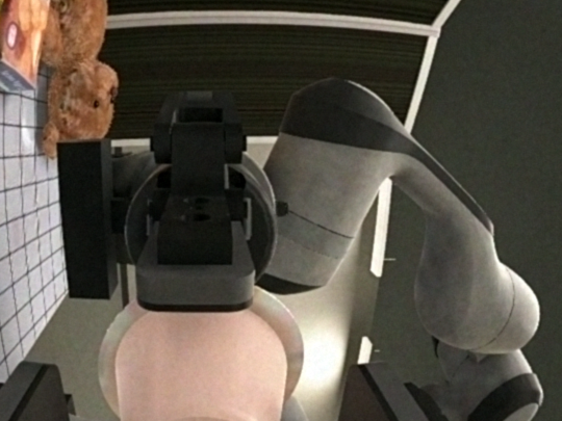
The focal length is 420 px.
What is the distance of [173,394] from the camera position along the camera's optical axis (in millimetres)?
64

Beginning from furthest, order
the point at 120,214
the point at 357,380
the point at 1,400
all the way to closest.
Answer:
the point at 120,214, the point at 357,380, the point at 1,400

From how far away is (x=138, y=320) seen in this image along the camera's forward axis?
0.278ft

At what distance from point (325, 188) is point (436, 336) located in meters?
0.243

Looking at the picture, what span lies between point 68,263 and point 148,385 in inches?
6.73

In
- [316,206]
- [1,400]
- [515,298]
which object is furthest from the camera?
[515,298]

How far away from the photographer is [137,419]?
62 millimetres

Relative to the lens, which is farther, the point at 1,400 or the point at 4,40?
the point at 4,40

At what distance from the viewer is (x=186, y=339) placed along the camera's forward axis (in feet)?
0.247

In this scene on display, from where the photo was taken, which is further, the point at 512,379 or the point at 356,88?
the point at 512,379

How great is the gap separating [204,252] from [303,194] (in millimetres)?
235

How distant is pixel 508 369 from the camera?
0.462 m

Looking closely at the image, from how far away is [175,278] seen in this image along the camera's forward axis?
70 mm

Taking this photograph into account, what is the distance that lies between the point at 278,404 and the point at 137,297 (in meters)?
0.034

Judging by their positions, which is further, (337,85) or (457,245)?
(457,245)

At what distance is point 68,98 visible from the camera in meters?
0.488

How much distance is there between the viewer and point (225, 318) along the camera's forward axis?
0.271ft

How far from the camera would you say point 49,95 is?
1.642ft

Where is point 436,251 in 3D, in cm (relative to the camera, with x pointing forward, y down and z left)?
(41.3, 4.1, -16.2)

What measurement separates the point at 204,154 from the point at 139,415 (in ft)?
0.223

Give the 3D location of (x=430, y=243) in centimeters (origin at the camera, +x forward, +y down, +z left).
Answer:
(42.4, 3.5, -15.8)

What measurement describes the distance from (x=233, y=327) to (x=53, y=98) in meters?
0.539

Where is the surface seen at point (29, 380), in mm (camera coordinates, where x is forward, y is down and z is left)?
(60, 31, 43)
